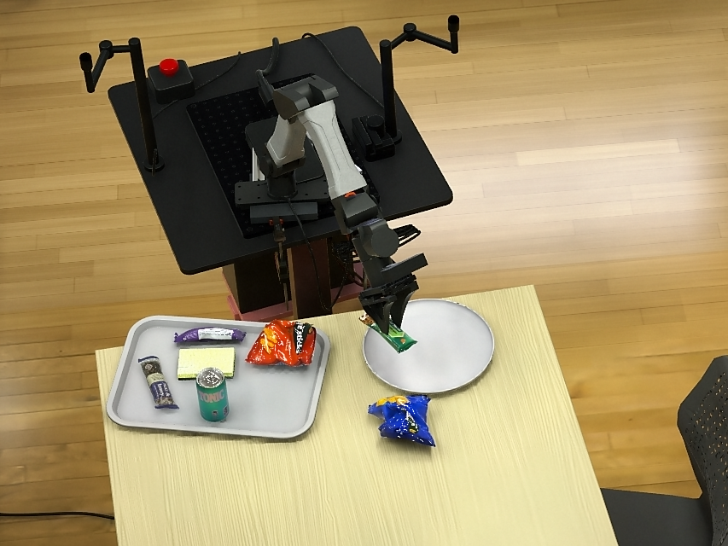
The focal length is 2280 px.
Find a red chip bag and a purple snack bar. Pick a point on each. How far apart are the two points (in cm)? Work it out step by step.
Red chip bag: pixel (274, 341), depth ≈ 456.6 cm
Purple snack bar: pixel (211, 333), depth ≈ 461.5 cm
Difference across the image ≈ 13.2 cm
Depth difference = 461.5 - 456.6 = 4.9 cm
Distance = √(difference across the image² + depth difference²) = √(13.2² + 4.9²) = 14.1 cm
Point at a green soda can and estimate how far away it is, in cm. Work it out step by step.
Pixel: (208, 409)
Edge pixels: (208, 367), (216, 422)
Size in the image = √((216 - 208)² + (422 - 367)²) = 56 px
True size ≈ 11.1 cm
Depth = focal length × true size / size in the image = 2280 × 11.1 / 56 = 451.9 cm
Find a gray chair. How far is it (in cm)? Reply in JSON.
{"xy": [627, 507], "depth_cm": 466.0}
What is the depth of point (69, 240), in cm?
594.8
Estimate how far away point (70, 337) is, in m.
5.68
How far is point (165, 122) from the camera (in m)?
5.04
